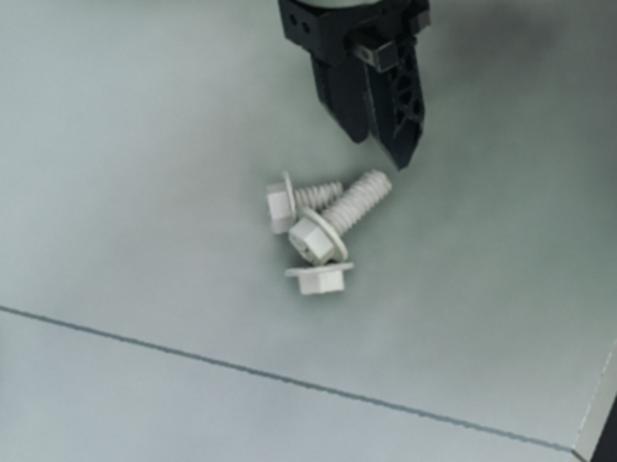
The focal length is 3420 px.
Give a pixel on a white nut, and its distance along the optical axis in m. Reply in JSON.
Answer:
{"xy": [321, 279], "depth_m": 1.627}

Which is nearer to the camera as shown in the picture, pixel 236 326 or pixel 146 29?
pixel 236 326

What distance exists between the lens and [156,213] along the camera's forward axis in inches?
67.93

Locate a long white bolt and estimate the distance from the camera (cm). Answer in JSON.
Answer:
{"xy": [314, 234], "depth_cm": 163.3}

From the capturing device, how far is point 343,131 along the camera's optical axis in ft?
5.540

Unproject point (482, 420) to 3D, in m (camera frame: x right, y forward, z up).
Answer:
(0.080, 1.573, -0.087)

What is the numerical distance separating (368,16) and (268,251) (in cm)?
16.5

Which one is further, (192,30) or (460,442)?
(192,30)

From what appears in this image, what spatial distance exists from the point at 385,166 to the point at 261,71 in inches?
4.04

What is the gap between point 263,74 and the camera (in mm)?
1731

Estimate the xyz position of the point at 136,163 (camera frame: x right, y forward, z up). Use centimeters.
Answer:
(-8.8, 174.7, 3.4)

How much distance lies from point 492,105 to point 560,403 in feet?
0.557

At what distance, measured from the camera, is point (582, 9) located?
1649 millimetres

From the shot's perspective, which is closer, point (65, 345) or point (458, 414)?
point (458, 414)

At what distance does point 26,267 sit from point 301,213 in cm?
18.3

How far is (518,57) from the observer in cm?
165.5

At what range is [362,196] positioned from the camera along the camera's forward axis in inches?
64.80

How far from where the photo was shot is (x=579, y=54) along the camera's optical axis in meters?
1.638

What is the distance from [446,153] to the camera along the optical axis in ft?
5.417
